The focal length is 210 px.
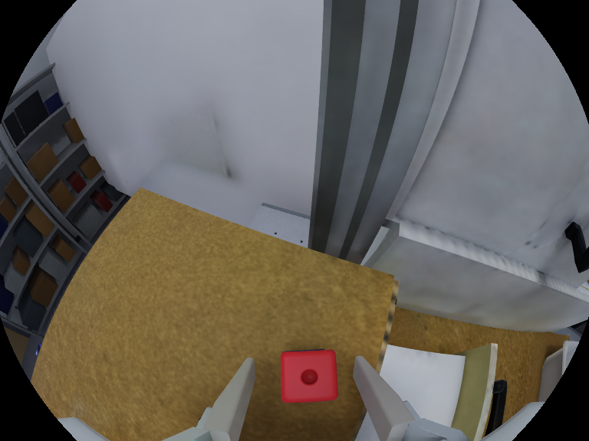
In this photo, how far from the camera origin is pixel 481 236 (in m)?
0.191

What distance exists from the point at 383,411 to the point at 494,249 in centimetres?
26.6

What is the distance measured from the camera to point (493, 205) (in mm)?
157

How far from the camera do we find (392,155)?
14.6cm

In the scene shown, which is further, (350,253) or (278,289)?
(350,253)

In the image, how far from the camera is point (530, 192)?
0.121 meters

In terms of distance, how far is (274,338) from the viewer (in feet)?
0.564

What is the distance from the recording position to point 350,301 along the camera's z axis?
194 millimetres

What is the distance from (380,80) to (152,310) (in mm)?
286

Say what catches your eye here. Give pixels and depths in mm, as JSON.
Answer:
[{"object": "red block", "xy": [311, 383], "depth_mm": 97}]

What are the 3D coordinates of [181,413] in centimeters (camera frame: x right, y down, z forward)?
(-10.4, 17.7, 11.8)

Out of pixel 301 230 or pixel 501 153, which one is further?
pixel 301 230

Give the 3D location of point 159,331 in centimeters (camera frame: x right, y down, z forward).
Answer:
(-13.8, 11.3, 16.6)

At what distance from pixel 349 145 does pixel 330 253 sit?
16.4 centimetres

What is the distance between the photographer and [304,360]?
10.6 centimetres

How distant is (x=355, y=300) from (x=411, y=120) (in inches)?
6.53

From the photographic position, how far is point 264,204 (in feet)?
2.751

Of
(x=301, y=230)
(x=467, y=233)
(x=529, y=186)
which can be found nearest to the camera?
(x=529, y=186)
